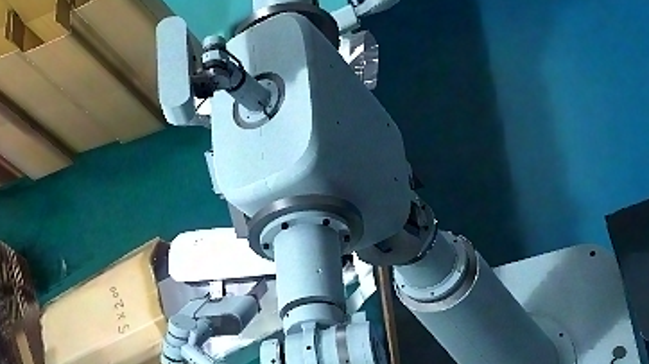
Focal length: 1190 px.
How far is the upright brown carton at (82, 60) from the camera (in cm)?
261.8
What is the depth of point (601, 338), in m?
2.492
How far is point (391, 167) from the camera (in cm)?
181.7
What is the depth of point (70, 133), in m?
2.879
